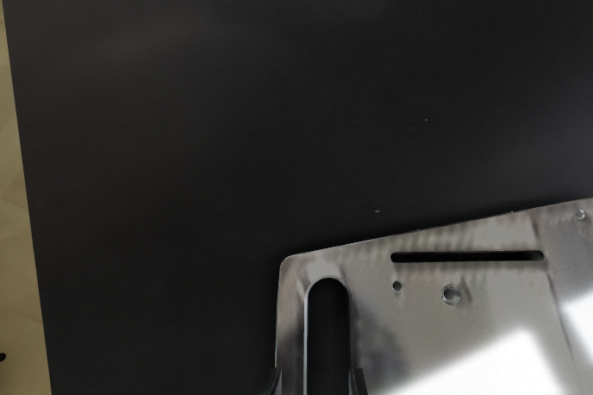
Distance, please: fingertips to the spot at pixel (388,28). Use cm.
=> approximately 26 cm
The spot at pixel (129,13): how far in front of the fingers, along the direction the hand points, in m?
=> approximately 0.08 m
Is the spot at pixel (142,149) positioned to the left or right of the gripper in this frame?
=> left
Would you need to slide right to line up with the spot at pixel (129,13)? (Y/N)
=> N
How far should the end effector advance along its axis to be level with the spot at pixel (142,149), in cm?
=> approximately 5 cm
